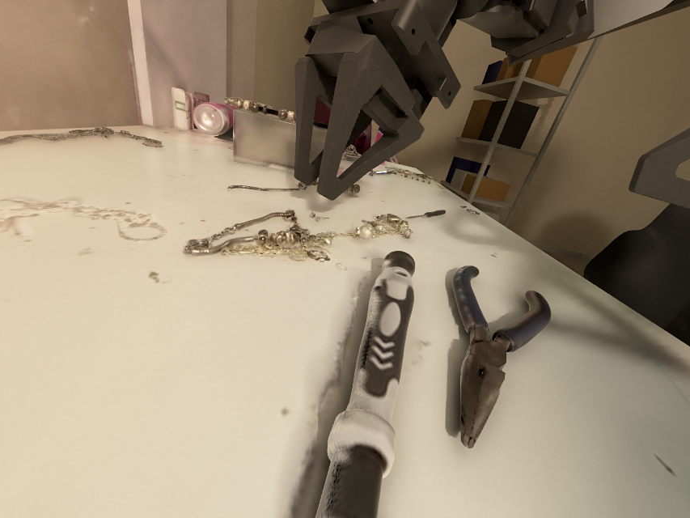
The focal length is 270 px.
> Find the depth of the blue handled needle nose pliers at [488, 379].
8.9 centimeters.
> In this picture, how far from the camera is the beaded charm bracelet at [232, 101]?
32.8 centimeters.
> how far away is the gold chain necklace at [391, 218] from the camera in this shot
24.1 centimeters.
> i need the depth for the point at [141, 43]
37.2 centimeters.
